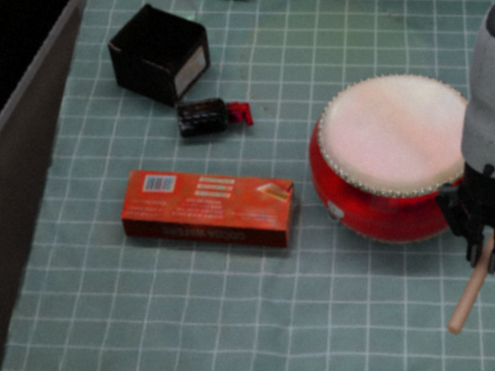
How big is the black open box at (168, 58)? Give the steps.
Actual size ≈ 14.7 cm
Opposite edges: (113, 36), (203, 72)
Size in the image = sqrt((203 - 113)^2 + (72 - 36)^2) = 97 px
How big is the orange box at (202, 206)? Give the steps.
Actual size ≈ 23.1 cm
Opposite edges: (124, 201), (292, 213)
Size in the image = sqrt((292 - 124)^2 + (213 - 201)^2) = 168 px
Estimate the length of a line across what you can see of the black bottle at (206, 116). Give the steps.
Actual size ≈ 7.2 cm
Opposite edges: (178, 121), (226, 113)
Size in the image = sqrt((226 - 178)^2 + (121 - 113)^2) = 49 px
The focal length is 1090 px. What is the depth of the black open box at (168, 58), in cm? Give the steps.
Distance from the camera = focal length * actual size / size in the image = 1090 * 14.7 / 97 = 165.2 cm
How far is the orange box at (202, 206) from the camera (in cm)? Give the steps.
Distance from the camera = focal length * actual size / size in the image = 1090 * 23.1 / 168 = 149.9 cm
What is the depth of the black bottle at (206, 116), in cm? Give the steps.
Distance from the camera = focal length * actual size / size in the image = 1090 * 7.2 / 49 = 160.2 cm
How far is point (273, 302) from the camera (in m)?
1.425
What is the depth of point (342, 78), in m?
1.684
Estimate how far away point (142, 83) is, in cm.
164.0
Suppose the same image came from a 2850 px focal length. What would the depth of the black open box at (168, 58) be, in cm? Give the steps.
Distance from the camera = focal length * actual size / size in the image = 2850 * 14.7 / 97 = 431.9 cm
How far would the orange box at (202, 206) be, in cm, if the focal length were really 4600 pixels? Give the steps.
Distance from the camera = focal length * actual size / size in the image = 4600 * 23.1 / 168 = 632.5 cm
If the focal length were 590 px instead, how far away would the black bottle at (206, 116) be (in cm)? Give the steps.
Distance from the camera = focal length * actual size / size in the image = 590 * 7.2 / 49 = 86.7 cm
